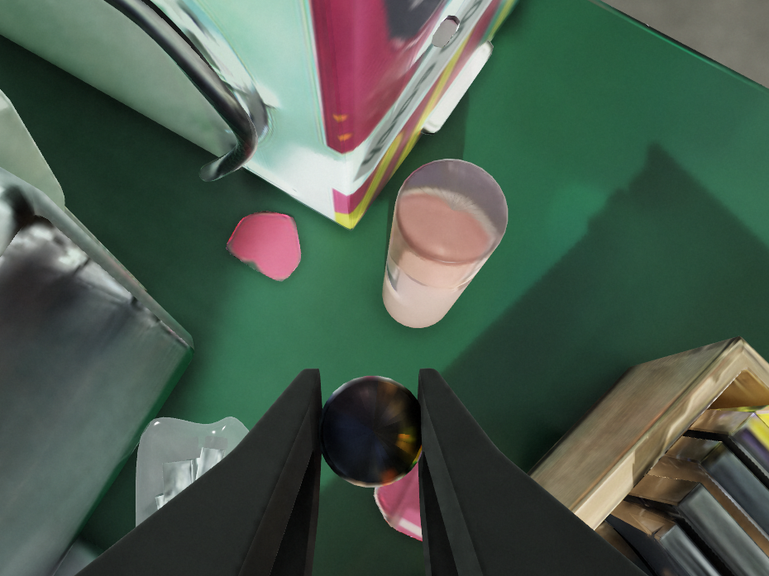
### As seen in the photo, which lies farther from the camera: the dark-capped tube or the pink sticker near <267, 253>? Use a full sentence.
Comparing how far the dark-capped tube and the pink sticker near <267, 253> are from the camera, the farther is the pink sticker.

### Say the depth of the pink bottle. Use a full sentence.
The pink bottle appears at a camera distance of 210 millimeters.

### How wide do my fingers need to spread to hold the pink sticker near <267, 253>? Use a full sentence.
To fit around the pink sticker near <267, 253>, the fingers should spread 37 millimeters.

